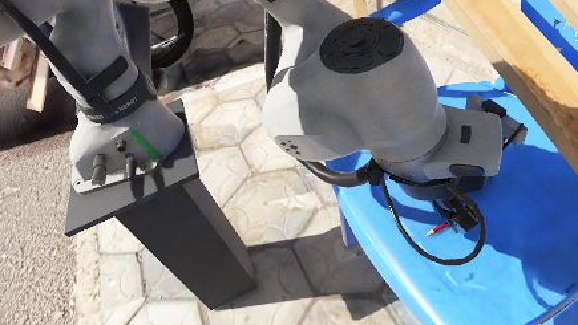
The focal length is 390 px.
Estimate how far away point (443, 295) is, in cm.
49.5
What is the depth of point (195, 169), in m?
0.657
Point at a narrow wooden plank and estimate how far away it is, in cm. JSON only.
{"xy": [566, 110], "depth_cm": 35.3}
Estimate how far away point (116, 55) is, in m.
0.606
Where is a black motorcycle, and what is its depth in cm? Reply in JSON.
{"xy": [137, 24], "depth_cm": 164.7}
